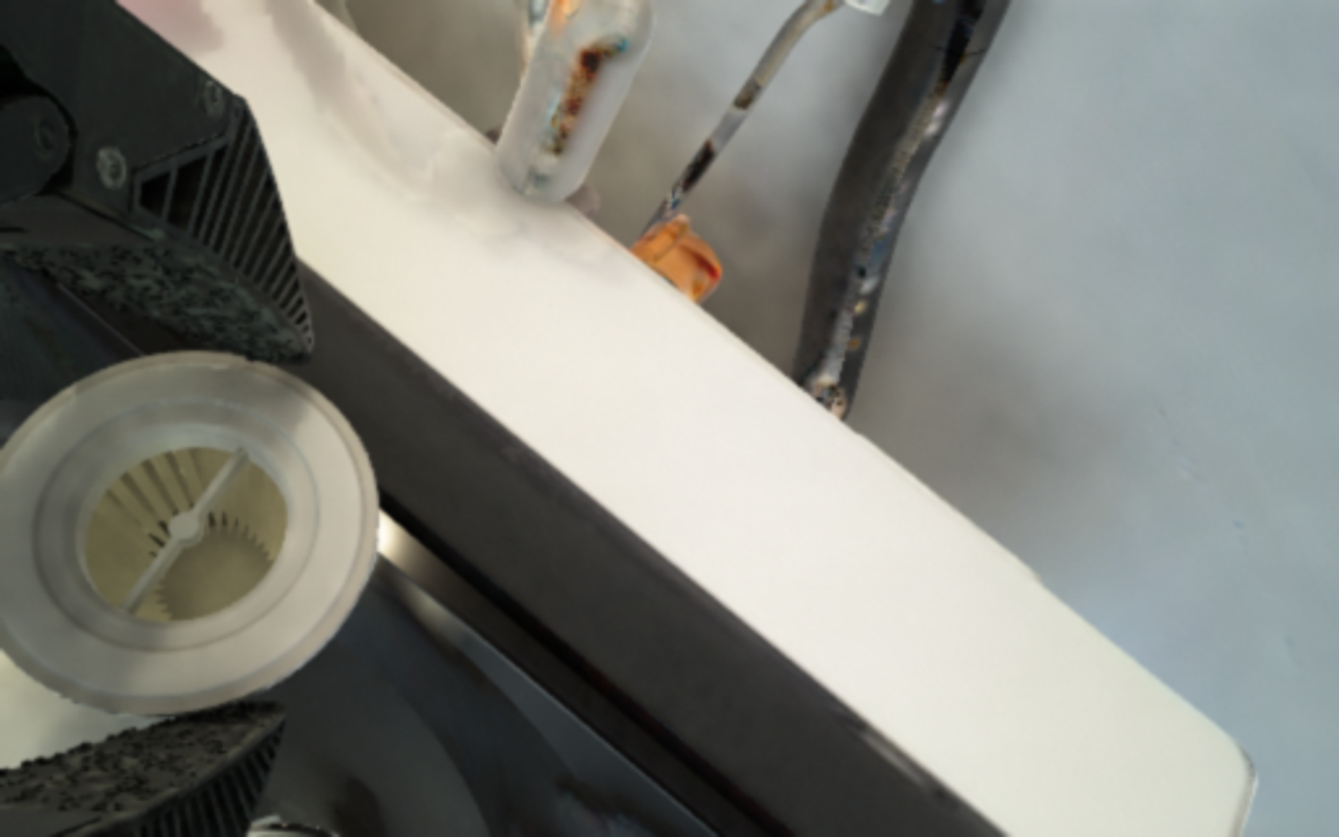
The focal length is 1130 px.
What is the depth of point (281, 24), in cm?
42.6
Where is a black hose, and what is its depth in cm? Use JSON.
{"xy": [877, 213], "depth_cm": 53.1}
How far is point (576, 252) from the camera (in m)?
0.416
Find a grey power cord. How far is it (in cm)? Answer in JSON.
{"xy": [741, 105], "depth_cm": 45.6}
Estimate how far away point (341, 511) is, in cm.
19.1
